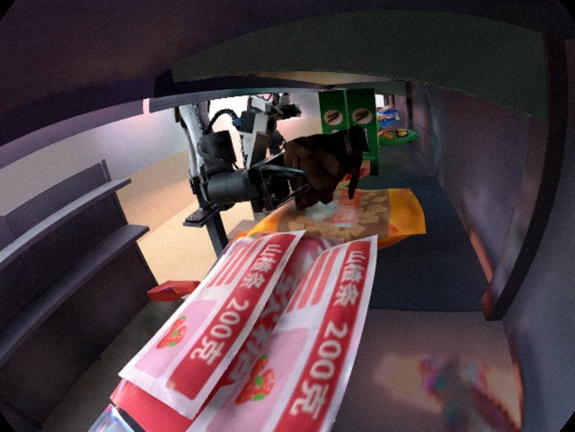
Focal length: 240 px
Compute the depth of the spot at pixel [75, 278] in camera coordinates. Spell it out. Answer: eight hundred ninety-nine millimetres
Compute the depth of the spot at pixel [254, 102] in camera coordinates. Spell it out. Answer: one thousand two hundred thirty-four millimetres
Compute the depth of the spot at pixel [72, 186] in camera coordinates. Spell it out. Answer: one thousand thirty-nine millimetres
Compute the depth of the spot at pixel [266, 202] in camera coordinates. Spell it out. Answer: three hundred thirty-five millimetres
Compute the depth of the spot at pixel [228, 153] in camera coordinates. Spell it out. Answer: three hundred seventy-nine millimetres
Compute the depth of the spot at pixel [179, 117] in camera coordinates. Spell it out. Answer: five hundred thirteen millimetres
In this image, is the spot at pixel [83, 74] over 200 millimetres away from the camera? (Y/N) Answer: N
